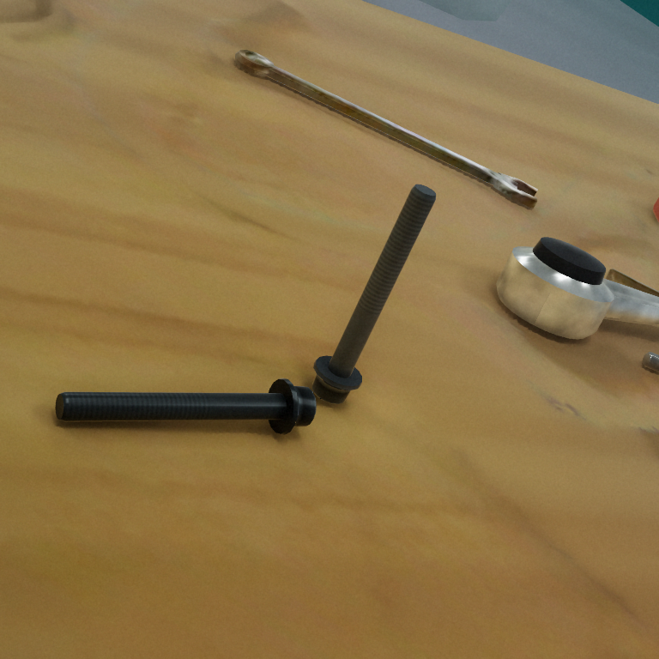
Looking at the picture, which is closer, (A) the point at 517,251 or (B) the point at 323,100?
(A) the point at 517,251

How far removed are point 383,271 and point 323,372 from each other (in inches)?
1.14

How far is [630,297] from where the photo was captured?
0.358 metres

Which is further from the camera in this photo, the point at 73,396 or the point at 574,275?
the point at 574,275

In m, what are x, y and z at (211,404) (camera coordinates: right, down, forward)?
(-0.024, 0.015, 0.223)

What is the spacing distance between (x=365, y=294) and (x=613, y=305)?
0.458 ft

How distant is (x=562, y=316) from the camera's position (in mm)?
335

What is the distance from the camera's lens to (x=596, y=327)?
34.5cm

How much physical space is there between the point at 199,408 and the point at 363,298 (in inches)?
1.86

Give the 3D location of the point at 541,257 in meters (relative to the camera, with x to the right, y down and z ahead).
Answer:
(0.067, -0.023, 0.341)

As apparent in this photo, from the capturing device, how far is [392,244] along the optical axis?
0.778 feet

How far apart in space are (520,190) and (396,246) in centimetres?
22.7

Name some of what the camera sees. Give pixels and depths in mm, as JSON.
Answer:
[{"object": "silver combination wrench", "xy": [336, 102], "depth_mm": 442}, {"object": "black handled ratchet", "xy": [534, 283], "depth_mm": 336}, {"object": "dark grey bolt", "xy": [283, 408], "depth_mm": 232}]

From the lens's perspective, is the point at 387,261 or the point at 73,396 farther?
the point at 387,261

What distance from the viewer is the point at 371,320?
0.805ft

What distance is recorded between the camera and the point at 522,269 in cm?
33.9

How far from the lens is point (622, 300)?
14.01 inches

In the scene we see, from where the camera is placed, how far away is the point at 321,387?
0.253m
